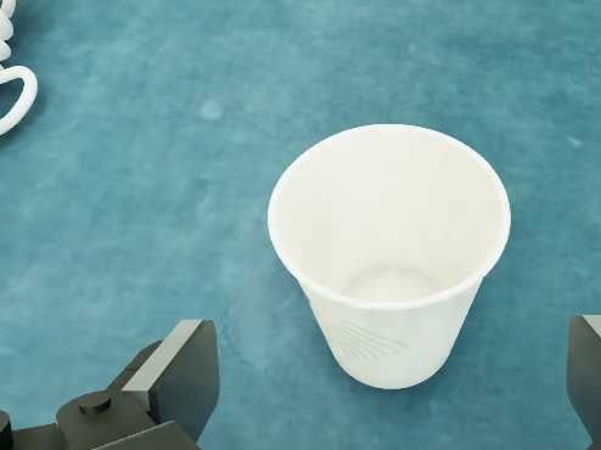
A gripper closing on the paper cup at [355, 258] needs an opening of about seventy-one millimetres.
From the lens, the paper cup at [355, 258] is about two hundred fifty-six millimetres away.
